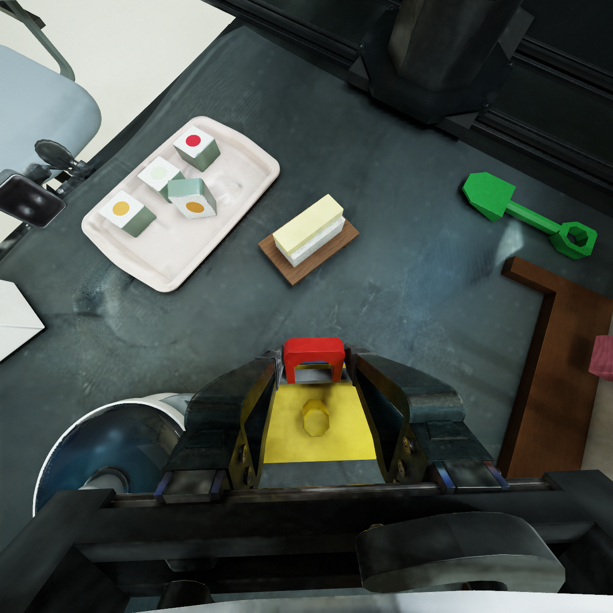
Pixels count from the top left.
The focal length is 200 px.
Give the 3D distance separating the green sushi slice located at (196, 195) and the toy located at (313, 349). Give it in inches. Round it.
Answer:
Approx. 8 in
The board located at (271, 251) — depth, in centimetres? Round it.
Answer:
Approx. 23 cm
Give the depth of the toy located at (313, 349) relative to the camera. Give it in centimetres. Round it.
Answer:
Approx. 13 cm
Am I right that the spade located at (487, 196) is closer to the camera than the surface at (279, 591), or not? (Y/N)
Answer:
N
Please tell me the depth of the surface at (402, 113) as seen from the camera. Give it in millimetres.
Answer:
Approx. 289 mm
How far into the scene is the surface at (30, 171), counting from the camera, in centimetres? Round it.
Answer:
Approx. 23 cm
